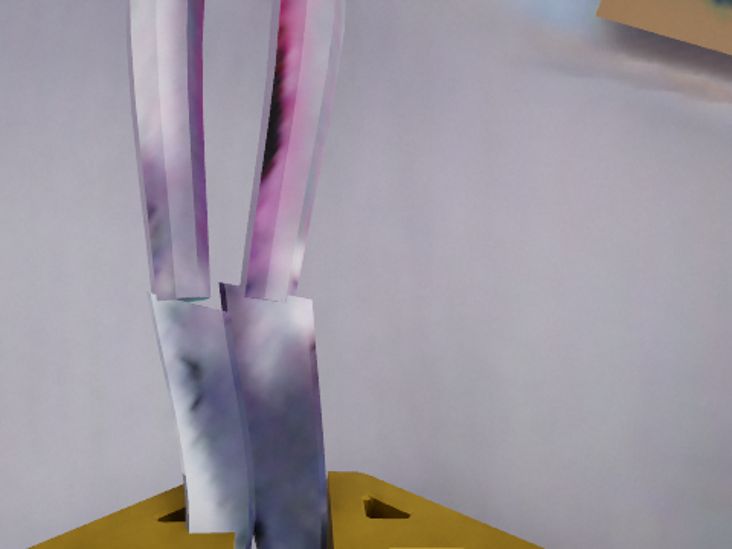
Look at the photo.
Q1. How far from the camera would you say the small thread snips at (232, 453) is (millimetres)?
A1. 74 mm.

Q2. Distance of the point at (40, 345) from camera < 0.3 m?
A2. Yes.

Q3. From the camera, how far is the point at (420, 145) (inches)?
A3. 5.6 in.

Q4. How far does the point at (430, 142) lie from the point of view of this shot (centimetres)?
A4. 14.2 cm.

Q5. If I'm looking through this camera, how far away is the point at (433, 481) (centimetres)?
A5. 12.9 cm.

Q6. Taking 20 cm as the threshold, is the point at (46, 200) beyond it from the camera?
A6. No.

